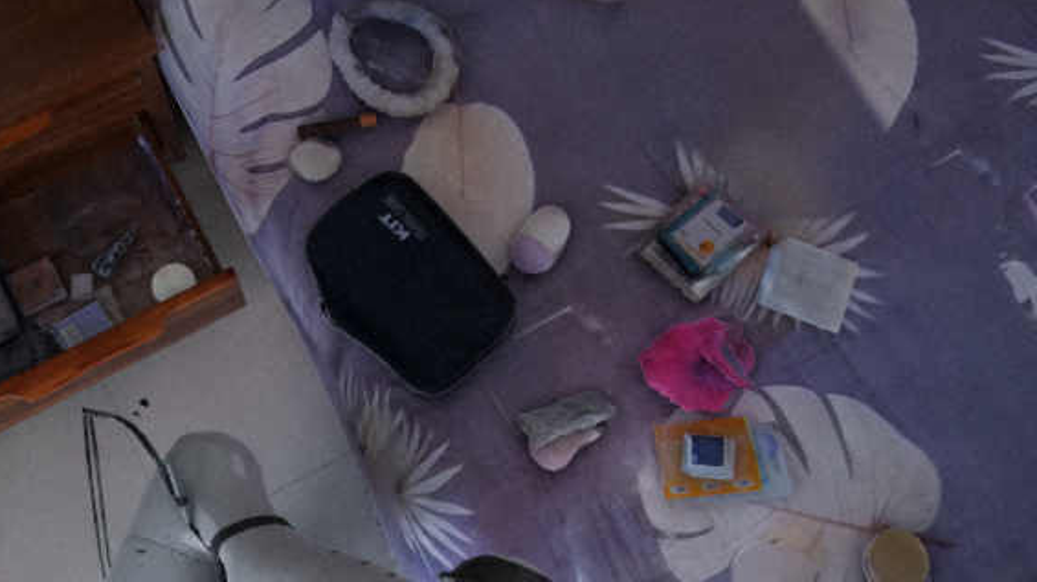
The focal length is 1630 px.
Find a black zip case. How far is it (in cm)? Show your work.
Position in the image: (388, 224)
Edges: (330, 208), (480, 365)
Apparent size = sqrt((480 - 330)^2 + (365 - 208)^2) = 217 px
Real size: about 27.0 cm
Distance = focal length * real size / apparent size = 1630 * 27.0 / 217 = 202.8 cm
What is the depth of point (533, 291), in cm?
208.3
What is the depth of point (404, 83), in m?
2.170
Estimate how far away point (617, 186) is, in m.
2.138
